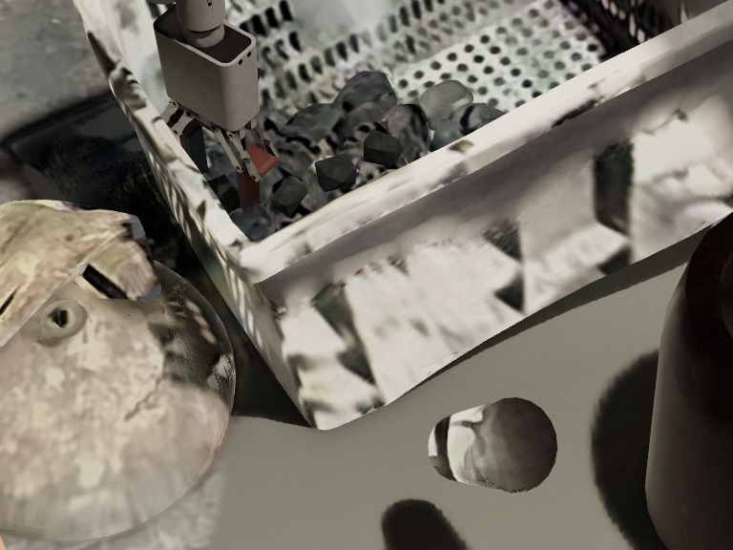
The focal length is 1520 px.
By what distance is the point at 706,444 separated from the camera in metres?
1.14

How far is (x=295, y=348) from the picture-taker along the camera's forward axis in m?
1.24

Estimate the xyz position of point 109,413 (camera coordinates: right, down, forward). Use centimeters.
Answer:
(-21.3, 11.5, 126.3)

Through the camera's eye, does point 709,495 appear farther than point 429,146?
No

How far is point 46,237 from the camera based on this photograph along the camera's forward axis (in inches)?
51.54

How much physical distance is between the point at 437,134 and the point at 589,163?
231 mm

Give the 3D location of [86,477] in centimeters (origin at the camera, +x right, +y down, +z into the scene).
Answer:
(-22.8, 16.5, 124.4)

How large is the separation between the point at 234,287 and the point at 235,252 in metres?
0.22

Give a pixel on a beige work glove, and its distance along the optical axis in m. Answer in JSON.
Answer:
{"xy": [33, 258], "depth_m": 1.295}

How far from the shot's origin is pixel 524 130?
115.7 centimetres

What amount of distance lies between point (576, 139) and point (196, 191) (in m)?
0.31

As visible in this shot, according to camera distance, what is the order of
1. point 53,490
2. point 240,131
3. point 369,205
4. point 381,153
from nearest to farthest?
point 369,205, point 53,490, point 240,131, point 381,153

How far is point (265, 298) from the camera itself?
3.891 ft

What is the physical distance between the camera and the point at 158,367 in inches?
50.92

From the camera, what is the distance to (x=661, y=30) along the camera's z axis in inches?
56.70

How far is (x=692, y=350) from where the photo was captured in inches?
44.22

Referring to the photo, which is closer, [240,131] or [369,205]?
[369,205]

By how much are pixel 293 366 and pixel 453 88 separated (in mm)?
385
